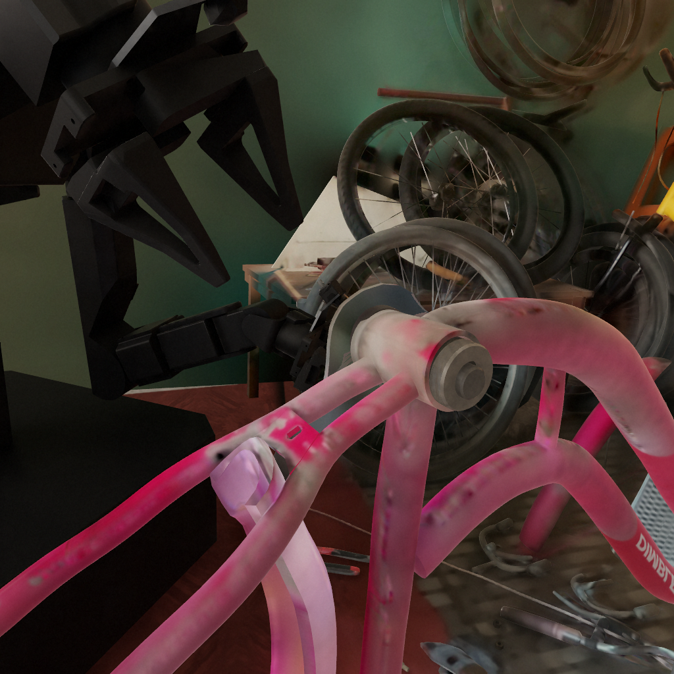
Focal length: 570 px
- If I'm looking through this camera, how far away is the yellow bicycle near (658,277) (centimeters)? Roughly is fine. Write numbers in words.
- One hundred fifty-three centimetres.
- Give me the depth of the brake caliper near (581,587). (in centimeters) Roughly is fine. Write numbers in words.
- Ninety-seven centimetres.
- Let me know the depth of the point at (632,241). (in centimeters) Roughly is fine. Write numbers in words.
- One hundred fifty-eight centimetres.
